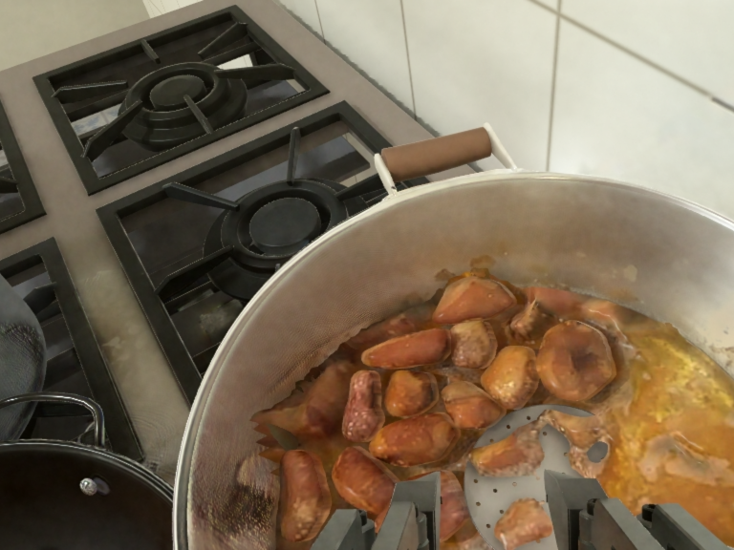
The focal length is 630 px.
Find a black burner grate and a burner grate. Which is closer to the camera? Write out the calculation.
Black burner grate: at (108, 212), depth ≈ 66.9 cm
Burner grate: at (48, 78), depth ≈ 87.3 cm
Comparison: 66.9 < 87.3
Closer to the camera: black burner grate
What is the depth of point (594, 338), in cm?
45.0
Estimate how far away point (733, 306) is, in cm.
42.3
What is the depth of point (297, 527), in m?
0.374
